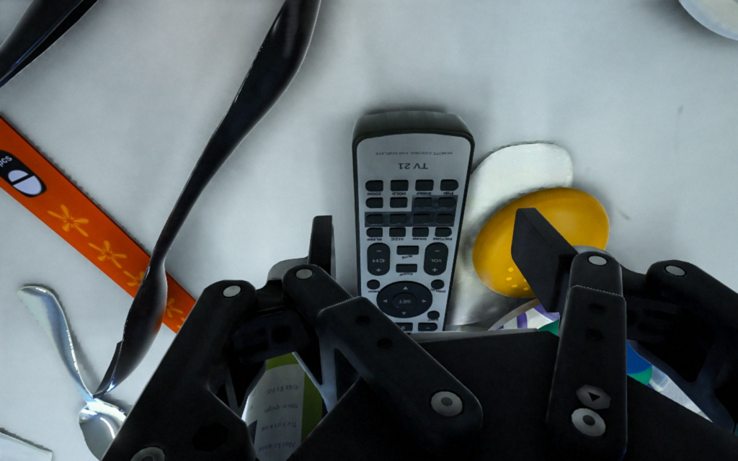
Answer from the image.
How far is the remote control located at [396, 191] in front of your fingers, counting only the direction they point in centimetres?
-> 2.0 centimeters.
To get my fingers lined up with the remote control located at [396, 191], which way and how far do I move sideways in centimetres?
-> Left: 0.7 centimeters.
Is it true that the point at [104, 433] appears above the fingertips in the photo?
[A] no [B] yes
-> [A] no
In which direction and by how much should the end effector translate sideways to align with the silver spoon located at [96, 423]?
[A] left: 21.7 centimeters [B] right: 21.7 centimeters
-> [A] left: 21.7 centimeters
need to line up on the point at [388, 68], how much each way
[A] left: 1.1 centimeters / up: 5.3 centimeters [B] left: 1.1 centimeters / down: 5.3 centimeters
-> [A] left: 1.1 centimeters / up: 5.3 centimeters
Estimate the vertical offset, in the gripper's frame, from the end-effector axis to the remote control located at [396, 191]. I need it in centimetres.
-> Up: 0.6 centimeters.
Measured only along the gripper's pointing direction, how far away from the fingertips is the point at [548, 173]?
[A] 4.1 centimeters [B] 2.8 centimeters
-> [A] 4.1 centimeters
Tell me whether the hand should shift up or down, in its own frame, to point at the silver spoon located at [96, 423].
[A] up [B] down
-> [B] down
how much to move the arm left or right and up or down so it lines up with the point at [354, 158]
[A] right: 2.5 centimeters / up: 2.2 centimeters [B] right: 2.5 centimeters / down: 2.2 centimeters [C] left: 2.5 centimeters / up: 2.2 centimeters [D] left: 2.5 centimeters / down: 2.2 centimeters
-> [C] left: 2.5 centimeters / up: 2.2 centimeters
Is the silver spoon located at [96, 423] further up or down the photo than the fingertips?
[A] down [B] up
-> [A] down
